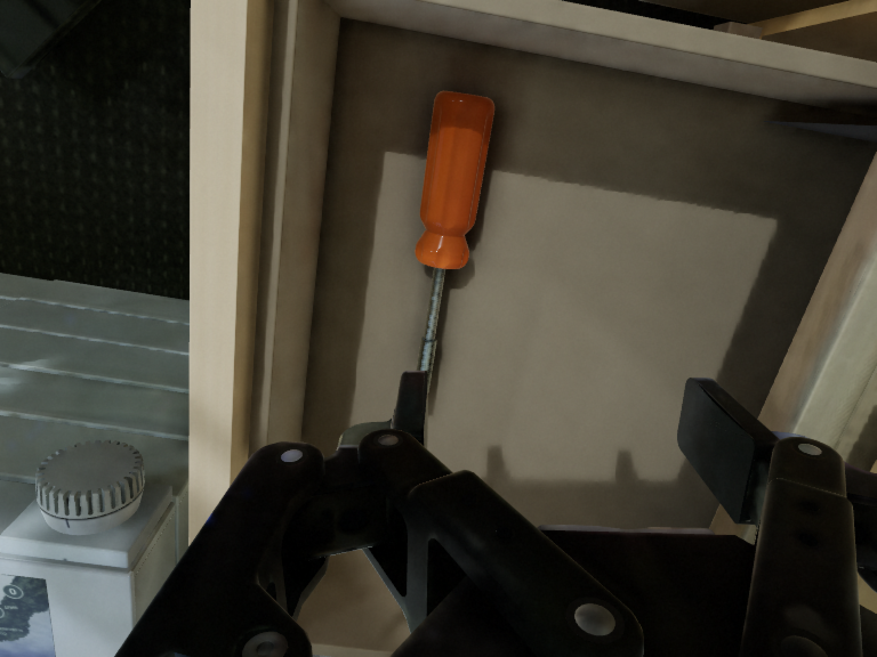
**Question:** Please estimate how far the orange screwdriver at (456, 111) lies ahead of the gripper tips along its pointing axis.
**Answer:** 13.8 cm

**Question:** How far laterally do the gripper fingers have to travel to be aligned with the orange screwdriver?
**Answer:** 2.7 cm left

**Question:** Camera distance of point (521, 82)?
**Answer:** 29.8 cm

**Question:** How far forward until the jaws are level with point (471, 221)?
**Answer:** 14.9 cm

**Question:** Should the gripper go up or down in the onboard camera view so it's aimed squarely at the orange screwdriver?
**Answer:** up

**Question:** how should the end effector move to reach point (855, 423), relative to itself
**Answer:** 12.2 cm right, 2.9 cm down, 3.8 cm forward

